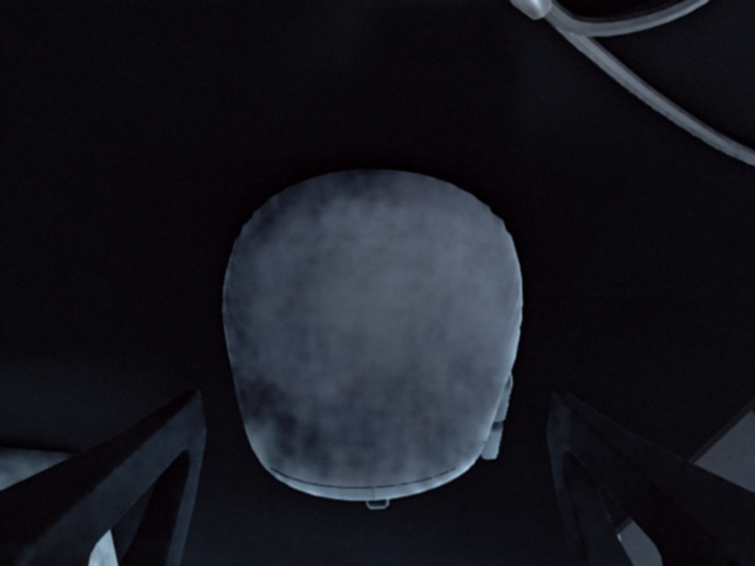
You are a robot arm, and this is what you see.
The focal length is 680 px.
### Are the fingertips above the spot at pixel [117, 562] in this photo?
Yes

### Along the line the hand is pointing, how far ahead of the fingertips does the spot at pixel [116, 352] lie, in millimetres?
Roughly 14 mm

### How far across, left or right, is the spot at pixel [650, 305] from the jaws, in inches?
Right 2.6 in

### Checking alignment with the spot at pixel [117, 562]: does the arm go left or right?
Left

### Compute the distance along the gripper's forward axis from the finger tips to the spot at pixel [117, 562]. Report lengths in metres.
Roughly 0.070 m

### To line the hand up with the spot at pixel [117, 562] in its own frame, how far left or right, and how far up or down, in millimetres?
Left 112 mm, down 140 mm

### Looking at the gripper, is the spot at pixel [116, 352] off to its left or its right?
Left

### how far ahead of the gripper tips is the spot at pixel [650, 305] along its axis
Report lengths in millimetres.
Roughly 8 mm

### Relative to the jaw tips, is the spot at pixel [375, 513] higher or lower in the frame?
Lower

